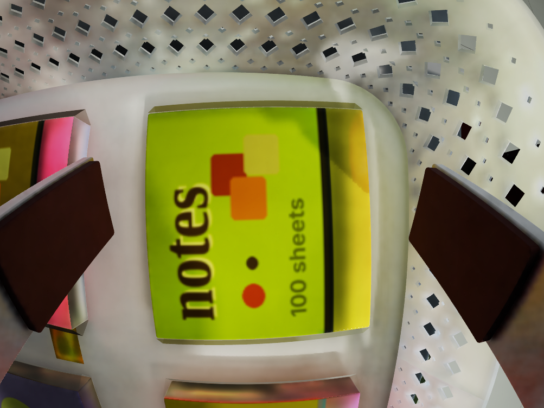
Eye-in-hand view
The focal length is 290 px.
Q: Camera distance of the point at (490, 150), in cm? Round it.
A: Around 7 centimeters
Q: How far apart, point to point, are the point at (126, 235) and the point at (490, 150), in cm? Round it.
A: Around 13 centimeters
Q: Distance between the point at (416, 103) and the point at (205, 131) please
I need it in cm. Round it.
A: Around 8 centimeters
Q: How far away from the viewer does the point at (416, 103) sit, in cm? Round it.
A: Around 10 centimeters
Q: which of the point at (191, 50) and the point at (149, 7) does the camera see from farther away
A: The point at (191, 50)
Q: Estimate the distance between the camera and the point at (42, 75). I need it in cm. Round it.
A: Around 9 centimeters
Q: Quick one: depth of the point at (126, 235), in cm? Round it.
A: Around 10 centimeters
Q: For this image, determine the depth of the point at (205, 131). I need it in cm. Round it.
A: Around 9 centimeters
